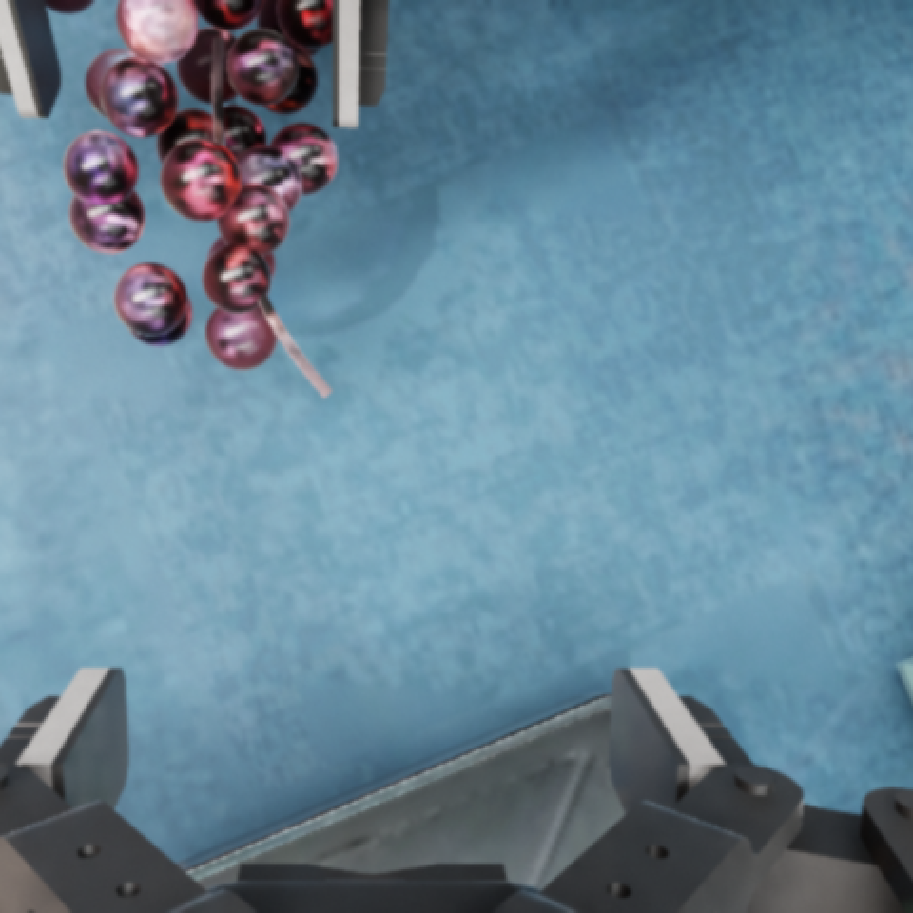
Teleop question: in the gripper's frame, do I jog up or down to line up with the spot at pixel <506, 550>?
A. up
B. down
B. down
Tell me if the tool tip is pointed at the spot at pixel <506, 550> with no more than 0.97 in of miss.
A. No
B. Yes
A. No
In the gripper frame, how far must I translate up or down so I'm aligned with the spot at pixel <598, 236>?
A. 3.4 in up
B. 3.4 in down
A. 3.4 in up
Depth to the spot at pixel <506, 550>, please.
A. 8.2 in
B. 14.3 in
B. 14.3 in
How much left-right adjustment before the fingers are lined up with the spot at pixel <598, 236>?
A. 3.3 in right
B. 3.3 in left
A. 3.3 in right
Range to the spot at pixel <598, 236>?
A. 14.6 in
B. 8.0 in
A. 14.6 in
